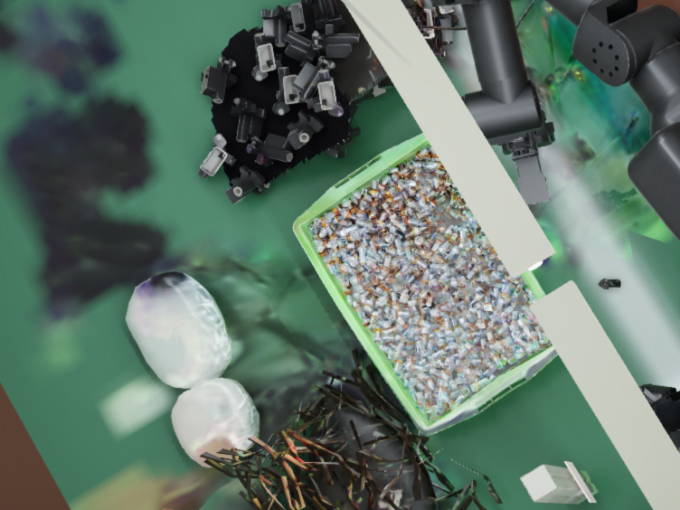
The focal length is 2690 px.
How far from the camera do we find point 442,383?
4368 mm

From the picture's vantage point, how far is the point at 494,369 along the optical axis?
4.365 metres

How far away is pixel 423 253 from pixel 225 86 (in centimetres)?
46.6

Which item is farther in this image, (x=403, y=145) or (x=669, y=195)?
(x=403, y=145)

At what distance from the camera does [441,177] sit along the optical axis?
444.7 centimetres

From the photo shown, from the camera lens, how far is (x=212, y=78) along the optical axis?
178.92 inches

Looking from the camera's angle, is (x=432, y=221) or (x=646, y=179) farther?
(x=432, y=221)

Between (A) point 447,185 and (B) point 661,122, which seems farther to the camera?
(A) point 447,185

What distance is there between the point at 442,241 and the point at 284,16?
47.9 cm

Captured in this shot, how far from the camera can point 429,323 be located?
4.415 metres

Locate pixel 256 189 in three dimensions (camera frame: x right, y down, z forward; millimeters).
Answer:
(-141, -111, 4548)

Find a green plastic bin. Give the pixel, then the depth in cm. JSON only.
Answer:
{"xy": [404, 148], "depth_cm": 441.7}

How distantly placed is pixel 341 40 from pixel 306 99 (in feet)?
0.372

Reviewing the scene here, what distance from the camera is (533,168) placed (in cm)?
430.2

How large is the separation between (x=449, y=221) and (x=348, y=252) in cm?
17.6

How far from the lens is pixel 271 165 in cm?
452.3

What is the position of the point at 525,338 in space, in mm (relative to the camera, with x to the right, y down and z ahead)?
(302, 136, 4365)

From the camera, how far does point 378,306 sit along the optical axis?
4418 mm
